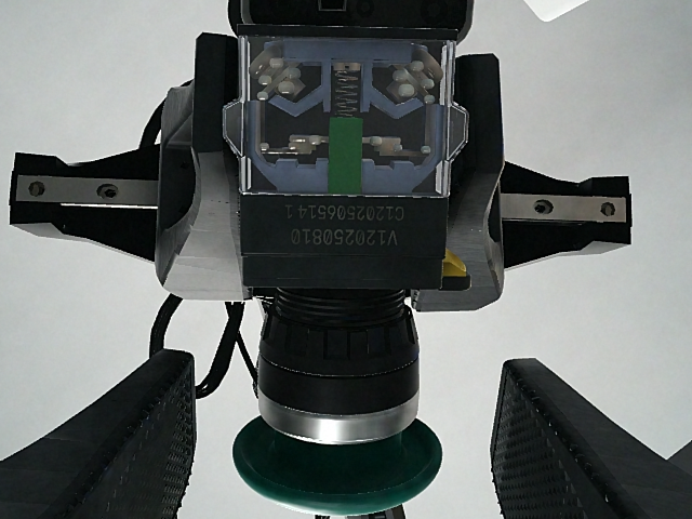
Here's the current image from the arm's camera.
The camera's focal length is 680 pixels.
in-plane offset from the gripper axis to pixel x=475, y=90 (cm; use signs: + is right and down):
(2.0, -5.3)
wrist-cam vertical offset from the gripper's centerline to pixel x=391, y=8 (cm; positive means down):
-6.1
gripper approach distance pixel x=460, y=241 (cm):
2.3
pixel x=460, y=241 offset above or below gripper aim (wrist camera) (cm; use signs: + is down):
-2.1
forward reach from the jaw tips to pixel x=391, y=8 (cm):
12.6
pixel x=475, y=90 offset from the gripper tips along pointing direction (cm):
0.6
